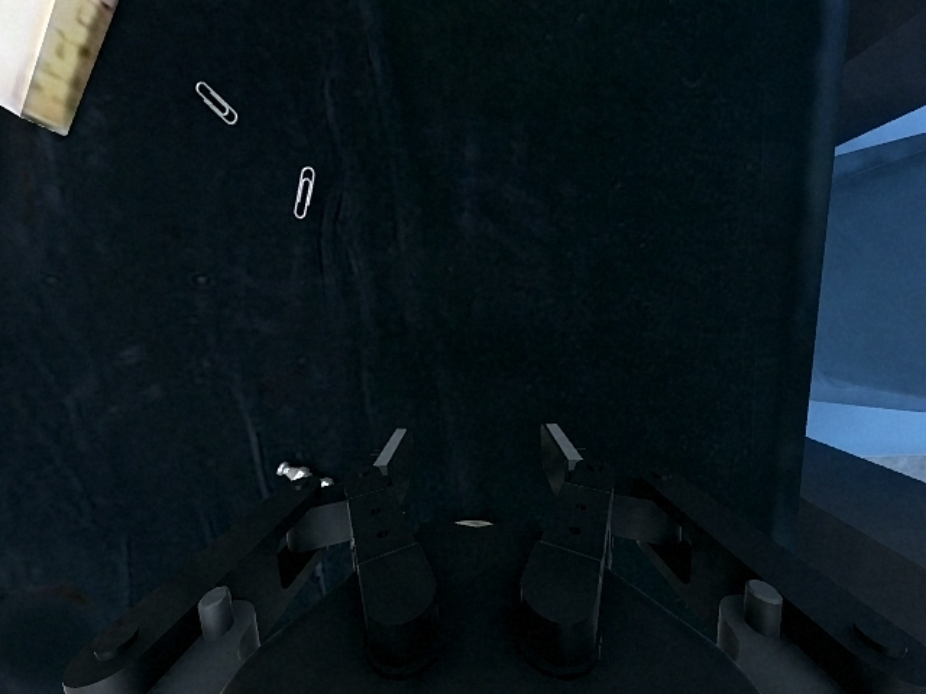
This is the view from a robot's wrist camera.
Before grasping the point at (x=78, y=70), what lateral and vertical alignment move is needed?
21.8 centimeters left and 19.5 centimeters up.

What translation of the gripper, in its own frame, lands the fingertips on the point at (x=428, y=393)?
2.8 centimeters left, 1.5 centimeters up and 3.7 centimeters forward.

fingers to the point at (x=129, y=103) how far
27.0 centimeters.

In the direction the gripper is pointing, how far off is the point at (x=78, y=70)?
3.9 centimeters.

